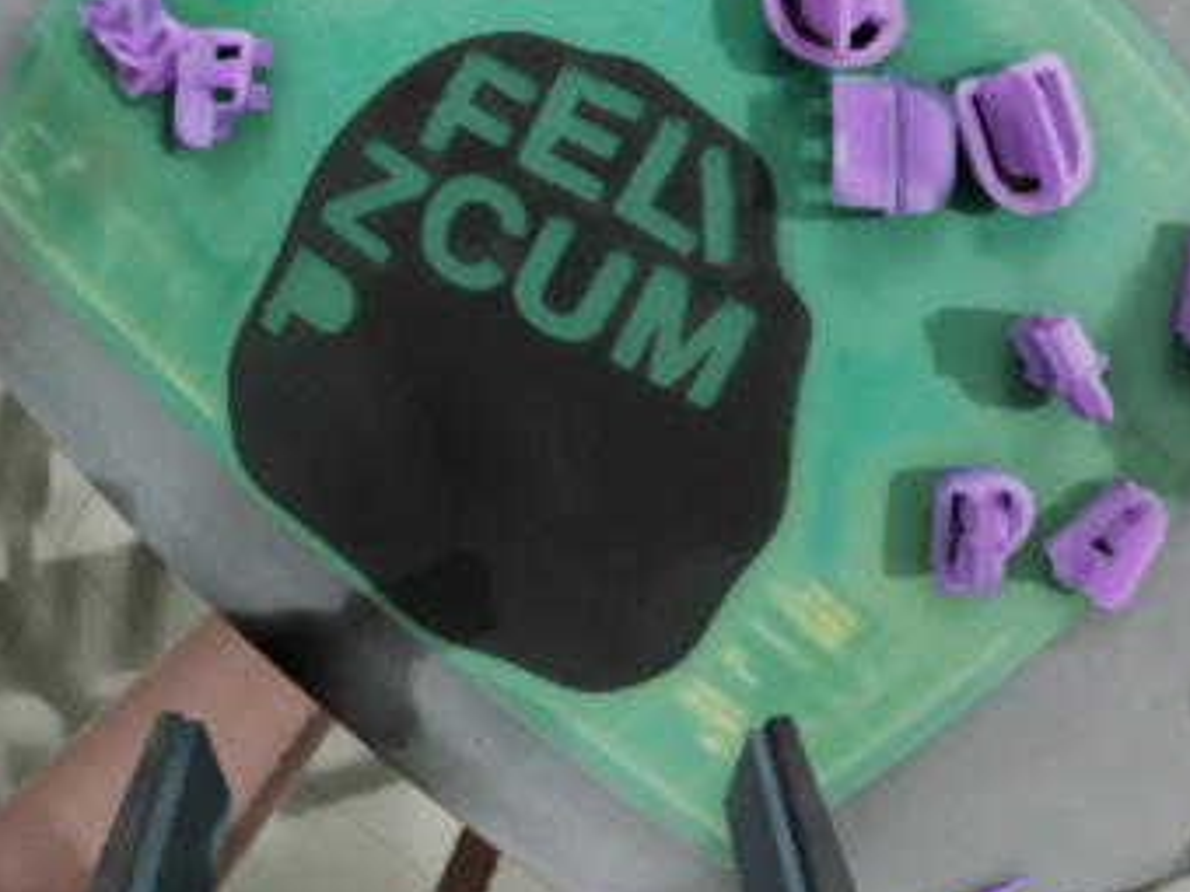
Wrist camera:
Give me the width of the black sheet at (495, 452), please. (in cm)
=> approximately 12.3 centimetres
